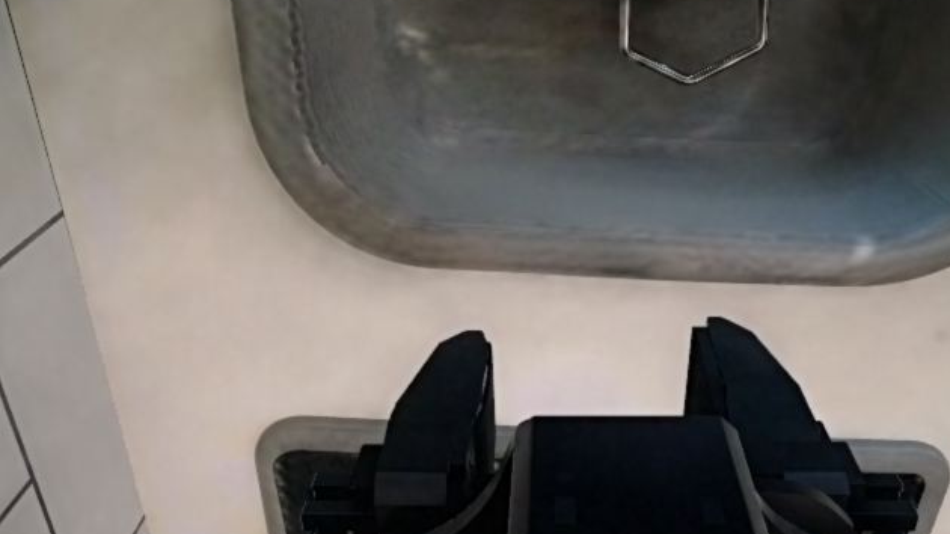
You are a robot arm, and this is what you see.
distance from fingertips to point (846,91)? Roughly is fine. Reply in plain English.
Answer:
Measured at the fingertips, my distance to point (846,91) is 13 cm.
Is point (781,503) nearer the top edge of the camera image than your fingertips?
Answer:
No.
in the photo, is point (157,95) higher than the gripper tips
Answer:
Yes.
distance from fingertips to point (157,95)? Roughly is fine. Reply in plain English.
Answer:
Measured at the fingertips, my distance to point (157,95) is 11 cm.
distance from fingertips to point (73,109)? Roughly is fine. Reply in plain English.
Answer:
Measured at the fingertips, my distance to point (73,109) is 13 cm.
